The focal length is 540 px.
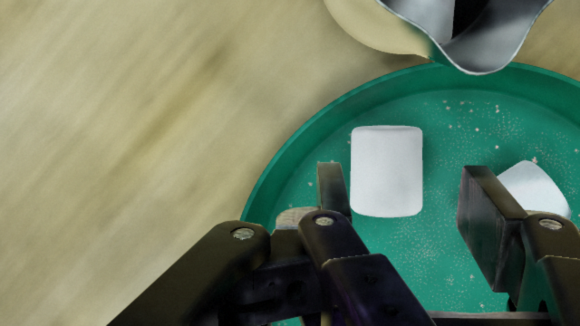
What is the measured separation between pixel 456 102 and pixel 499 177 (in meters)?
0.034

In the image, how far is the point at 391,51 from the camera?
0.676 ft

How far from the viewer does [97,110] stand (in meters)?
0.227

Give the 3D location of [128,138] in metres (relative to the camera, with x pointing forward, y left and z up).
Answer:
(0.229, 0.069, 0.011)

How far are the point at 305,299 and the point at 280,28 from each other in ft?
0.423

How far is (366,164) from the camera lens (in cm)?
19.8

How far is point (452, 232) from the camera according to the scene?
0.225 m

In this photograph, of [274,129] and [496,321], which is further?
[274,129]

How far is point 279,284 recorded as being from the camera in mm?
119

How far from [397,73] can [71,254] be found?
0.523 feet

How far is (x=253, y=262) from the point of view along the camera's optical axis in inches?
4.42

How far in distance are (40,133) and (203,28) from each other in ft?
0.273

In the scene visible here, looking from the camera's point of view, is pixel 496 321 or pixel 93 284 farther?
pixel 93 284

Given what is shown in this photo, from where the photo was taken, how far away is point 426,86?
21.3 centimetres

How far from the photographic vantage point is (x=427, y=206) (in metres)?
0.224

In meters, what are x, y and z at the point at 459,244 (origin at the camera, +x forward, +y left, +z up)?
(0.226, -0.071, -0.034)

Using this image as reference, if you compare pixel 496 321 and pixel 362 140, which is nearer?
pixel 496 321
